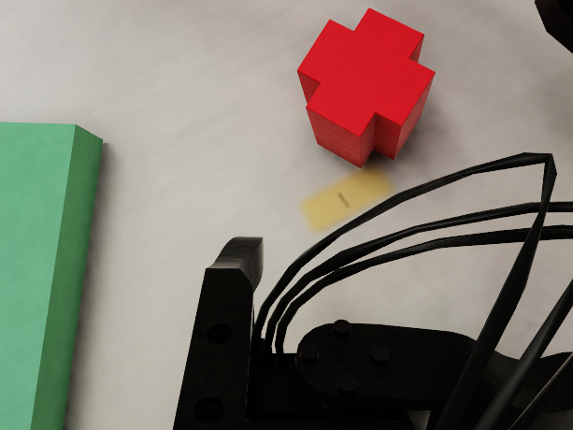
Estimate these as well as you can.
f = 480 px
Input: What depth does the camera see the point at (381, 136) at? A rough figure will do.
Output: approx. 17 cm
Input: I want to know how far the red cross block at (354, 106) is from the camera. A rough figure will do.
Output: approx. 15 cm
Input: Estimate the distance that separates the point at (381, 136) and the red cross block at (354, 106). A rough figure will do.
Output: approx. 2 cm
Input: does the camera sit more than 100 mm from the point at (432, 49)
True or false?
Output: true
